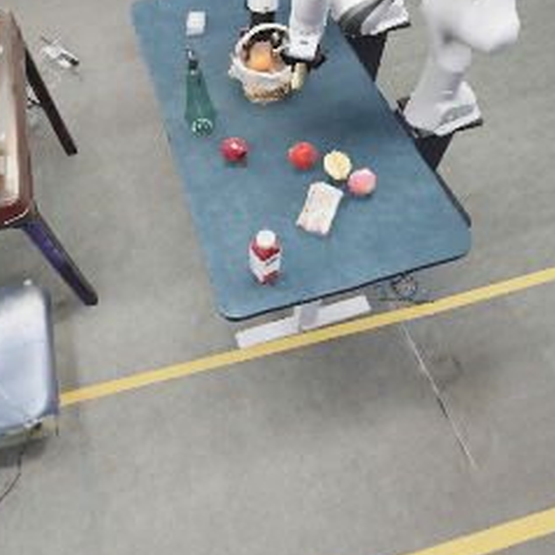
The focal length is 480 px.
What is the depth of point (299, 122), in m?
1.528
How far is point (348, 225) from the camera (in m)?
1.332
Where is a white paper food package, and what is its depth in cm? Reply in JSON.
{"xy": [329, 197], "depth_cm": 133.8}
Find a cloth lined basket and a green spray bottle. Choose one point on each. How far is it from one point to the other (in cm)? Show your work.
Cloth lined basket: at (276, 82), depth ≈ 146.9 cm
Green spray bottle: at (201, 122), depth ≈ 145.8 cm
Gap across the image ≈ 26.0 cm
Depth gap = 146.9 - 145.8 = 1.1 cm
Total distance = sqrt(gap across the image^2 + depth gap^2) = sqrt(26.0^2 + 1.1^2) = 26.0 cm
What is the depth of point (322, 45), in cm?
169.8
